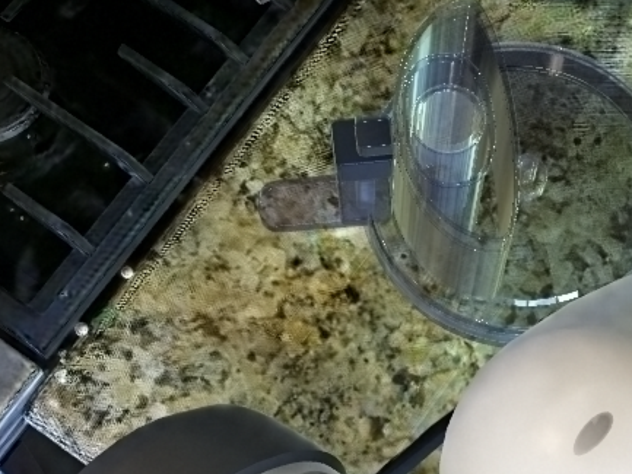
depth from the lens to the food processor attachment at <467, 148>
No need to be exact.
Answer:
94cm
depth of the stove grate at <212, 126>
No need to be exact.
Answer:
108cm
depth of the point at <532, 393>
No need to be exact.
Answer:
42cm
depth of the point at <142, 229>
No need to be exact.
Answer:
106cm
